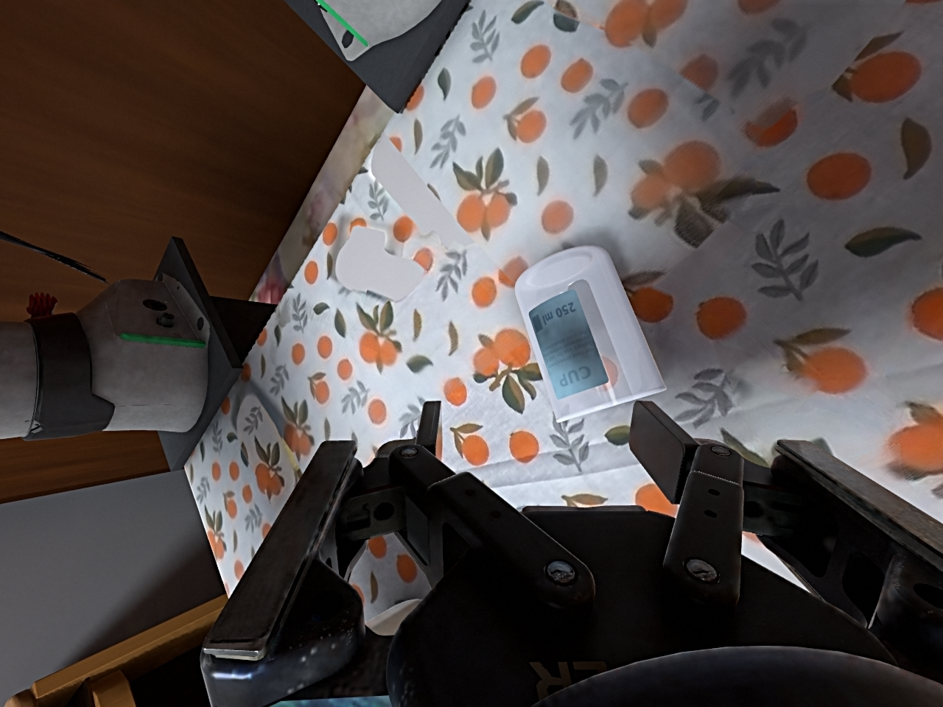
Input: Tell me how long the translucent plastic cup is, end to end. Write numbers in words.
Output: Eight centimetres.
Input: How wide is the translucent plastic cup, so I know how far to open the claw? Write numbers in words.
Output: Five centimetres.
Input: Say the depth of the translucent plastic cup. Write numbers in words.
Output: Nineteen centimetres.
